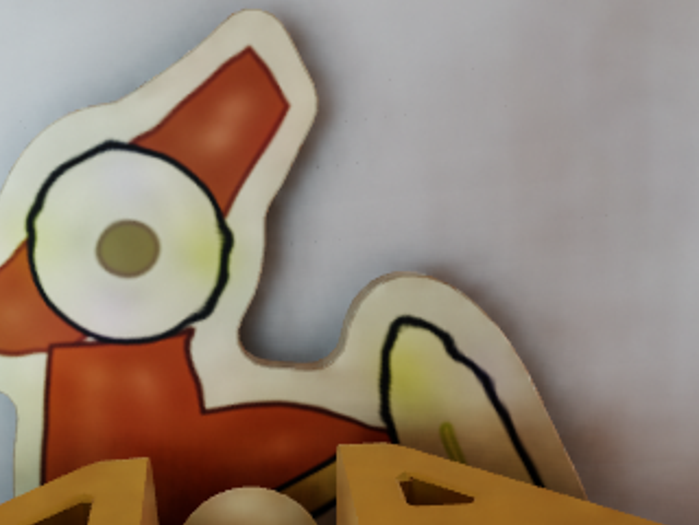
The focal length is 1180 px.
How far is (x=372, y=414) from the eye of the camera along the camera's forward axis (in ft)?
0.33

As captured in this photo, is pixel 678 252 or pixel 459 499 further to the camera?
pixel 678 252

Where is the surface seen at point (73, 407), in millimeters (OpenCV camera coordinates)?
(-23, 12, 98)

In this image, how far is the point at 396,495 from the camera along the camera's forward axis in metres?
0.08

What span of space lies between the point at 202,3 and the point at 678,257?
1.86 inches

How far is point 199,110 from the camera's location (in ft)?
0.32

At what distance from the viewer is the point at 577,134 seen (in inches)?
4.16

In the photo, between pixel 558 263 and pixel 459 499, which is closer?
pixel 459 499

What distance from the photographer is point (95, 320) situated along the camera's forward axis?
9.8 centimetres

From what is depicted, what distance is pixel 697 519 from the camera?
4.30 inches

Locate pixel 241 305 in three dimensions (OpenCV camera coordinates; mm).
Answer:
(-9, 4, 99)

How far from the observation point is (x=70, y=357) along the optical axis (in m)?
0.10

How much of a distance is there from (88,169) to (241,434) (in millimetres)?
26

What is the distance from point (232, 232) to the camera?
3.89 inches

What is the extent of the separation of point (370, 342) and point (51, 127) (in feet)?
0.11

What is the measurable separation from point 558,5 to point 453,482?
44 mm

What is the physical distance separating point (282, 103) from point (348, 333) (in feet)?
0.07

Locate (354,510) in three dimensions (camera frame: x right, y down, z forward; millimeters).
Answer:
(0, 17, 81)

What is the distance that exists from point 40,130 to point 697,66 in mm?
57

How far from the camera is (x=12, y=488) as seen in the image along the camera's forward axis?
0.334ft
